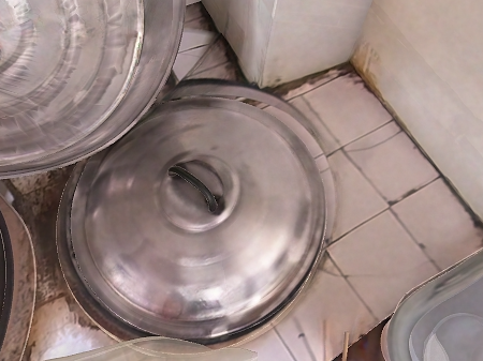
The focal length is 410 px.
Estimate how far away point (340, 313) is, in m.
0.697
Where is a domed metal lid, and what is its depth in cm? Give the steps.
Position in the image: (239, 247)
Endpoints: (101, 302), (300, 138)
Size in the image = √((300 − 101)² + (302 − 138)²) = 258 px
Actual size ≈ 45.4 cm
Depth = focal length × actual size / size in the image = 410 × 45.4 / 258 = 72.1 cm
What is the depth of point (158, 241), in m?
0.674
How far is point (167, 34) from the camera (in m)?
0.625
